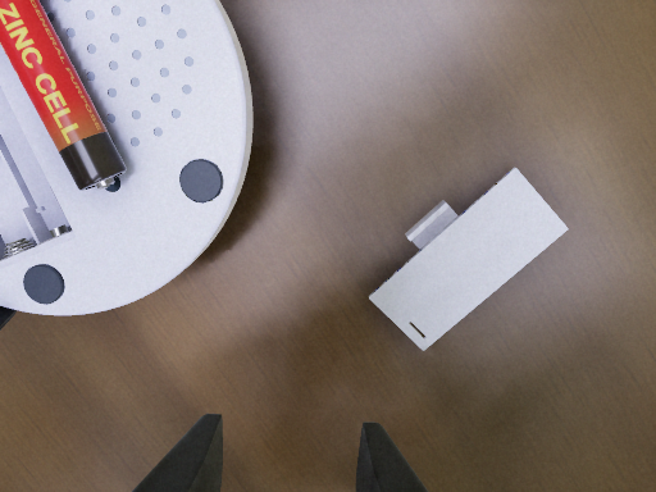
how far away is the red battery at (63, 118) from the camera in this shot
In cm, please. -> About 11.7 cm
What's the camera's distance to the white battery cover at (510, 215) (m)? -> About 0.167 m
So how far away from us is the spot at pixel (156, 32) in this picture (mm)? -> About 123 mm
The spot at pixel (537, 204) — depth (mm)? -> About 167 mm
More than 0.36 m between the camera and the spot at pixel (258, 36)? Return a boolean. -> False
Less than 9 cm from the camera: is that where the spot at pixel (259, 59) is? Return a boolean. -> False
